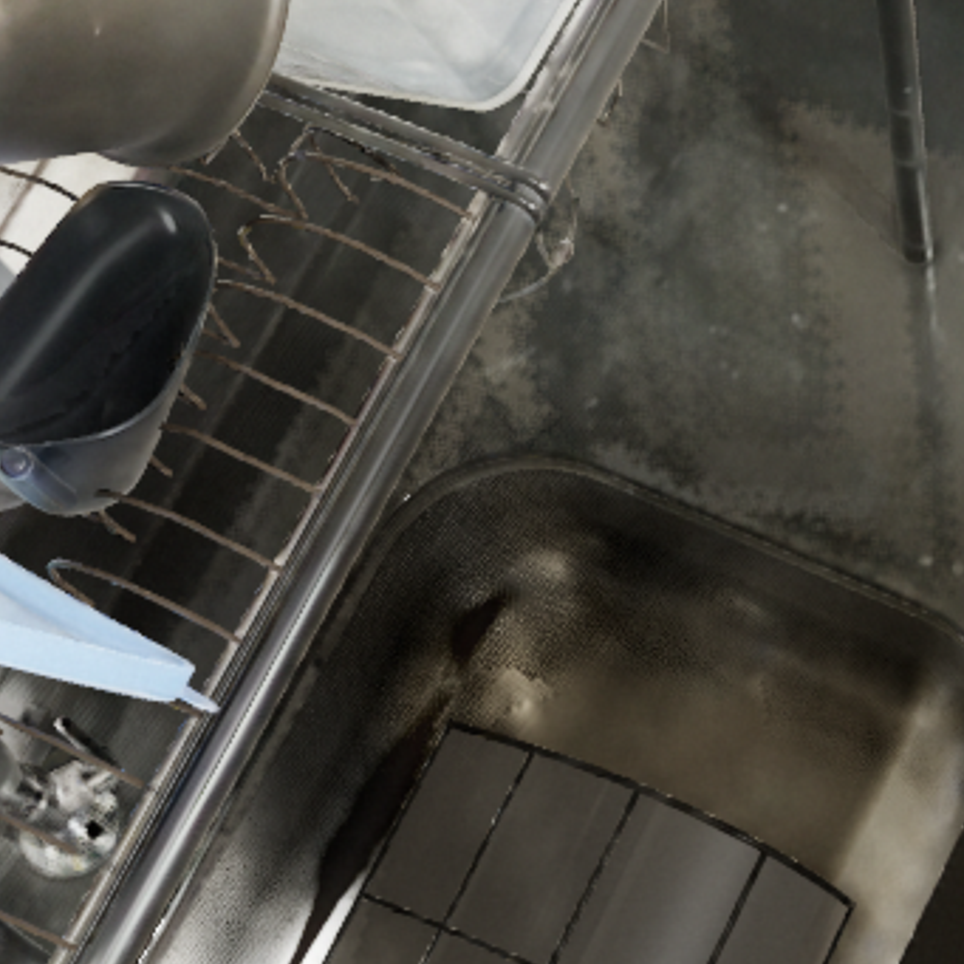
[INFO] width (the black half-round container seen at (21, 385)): 6 centimeters
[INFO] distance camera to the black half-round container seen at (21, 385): 70 centimeters
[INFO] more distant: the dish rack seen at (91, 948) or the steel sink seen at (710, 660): The steel sink
